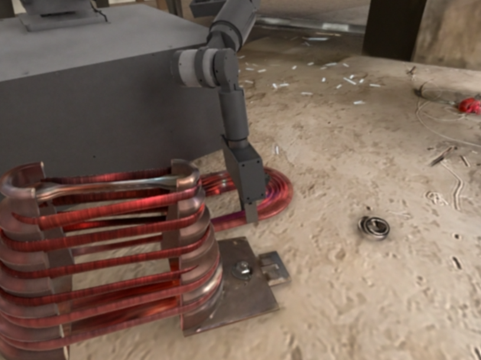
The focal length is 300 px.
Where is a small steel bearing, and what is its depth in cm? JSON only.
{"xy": [376, 234], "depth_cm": 62.2}
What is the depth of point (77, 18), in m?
0.758
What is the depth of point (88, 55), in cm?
56.9
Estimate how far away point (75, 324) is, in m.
0.409
